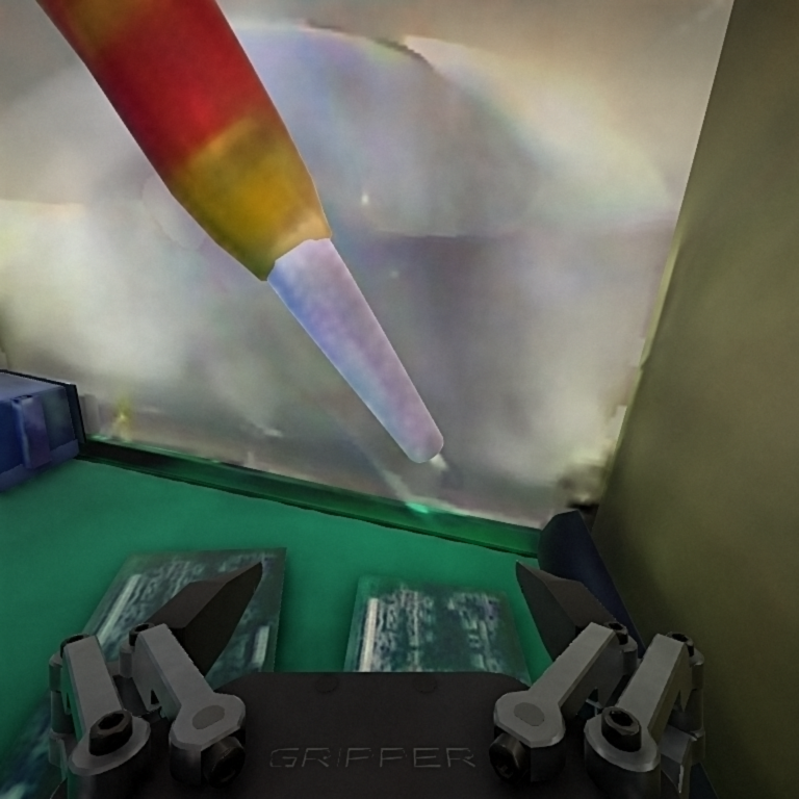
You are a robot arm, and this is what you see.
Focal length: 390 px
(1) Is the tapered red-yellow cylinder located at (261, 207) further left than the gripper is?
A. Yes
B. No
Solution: A
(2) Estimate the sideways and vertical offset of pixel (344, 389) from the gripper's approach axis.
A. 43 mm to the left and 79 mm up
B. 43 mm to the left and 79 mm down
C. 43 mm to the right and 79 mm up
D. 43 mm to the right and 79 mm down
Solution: A
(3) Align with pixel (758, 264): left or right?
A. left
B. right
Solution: B
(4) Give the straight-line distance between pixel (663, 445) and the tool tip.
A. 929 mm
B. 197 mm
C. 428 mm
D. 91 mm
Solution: B
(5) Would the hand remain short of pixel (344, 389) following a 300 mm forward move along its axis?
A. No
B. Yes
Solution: A
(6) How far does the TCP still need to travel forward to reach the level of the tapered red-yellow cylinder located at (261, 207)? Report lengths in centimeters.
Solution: 1.1 cm
